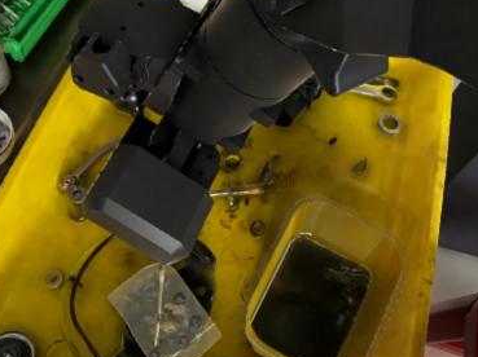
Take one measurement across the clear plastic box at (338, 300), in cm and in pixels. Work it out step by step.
Physical size ≈ 8.2 cm
Endpoints: (261, 262), (385, 324)
Size in the image = √((385 - 261)² + (324 - 262)²) = 139 px
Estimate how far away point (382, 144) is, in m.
0.49
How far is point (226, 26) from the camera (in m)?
0.28
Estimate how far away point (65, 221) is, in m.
0.43
